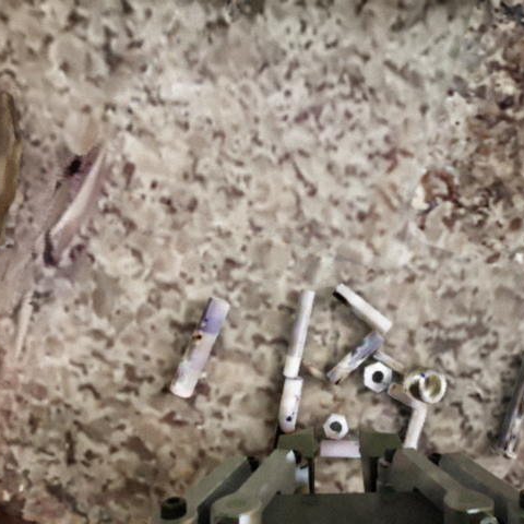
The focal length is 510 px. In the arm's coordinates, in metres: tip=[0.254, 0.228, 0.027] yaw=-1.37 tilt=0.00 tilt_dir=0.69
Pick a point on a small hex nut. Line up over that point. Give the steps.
Small hex nut: pixel (333, 435)
Spot straight below the gripper: (334, 423)
Offset right in the picture: about -0.001 m
Offset up in the picture: about -0.004 m
Picture right, in the arm's axes = (cos(yaw), sin(yaw)) = (cos(-1.37), sin(-1.37)) = (0.199, -0.980)
Picture up, in the arm's axes = (-sin(yaw), cos(yaw)) = (0.980, 0.199)
Move = offset right * picture right + offset up * picture up = -0.001 * (0.199, -0.980) + (-0.004) * (0.980, 0.199) = (-0.004, 0.000) m
Target = tip + move = (0.254, 0.228) + (-0.004, 0.000) = (0.250, 0.228) m
Distance to move = sqrt((-0.004)^2 + 0.000^2) = 0.004 m
Lined up already (within 0.02 m)? 0.004 < 0.02, so yes
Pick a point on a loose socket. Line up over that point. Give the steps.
Loose socket: pixel (426, 385)
Spot straight below the gripper: (334, 423)
Offset right in the picture: about 0.041 m
Offset up in the picture: about 0.018 m
Picture right, in the arm's axes = (cos(yaw), sin(yaw)) = (cos(-1.37), sin(-1.37)) = (0.199, -0.980)
Picture up, in the arm's axes = (-sin(yaw), cos(yaw)) = (0.980, 0.199)
Move = offset right * picture right + offset up * picture up = 0.041 * (0.199, -0.980) + 0.018 * (0.980, 0.199) = (0.026, -0.037) m
Target = tip + move = (0.254, 0.228) + (0.026, -0.037) = (0.280, 0.191) m
Distance to move = sqrt(0.026^2 + (-0.037)^2) = 0.045 m
Lined up already (within 0.02 m)? 0.045 >= 0.02, so no
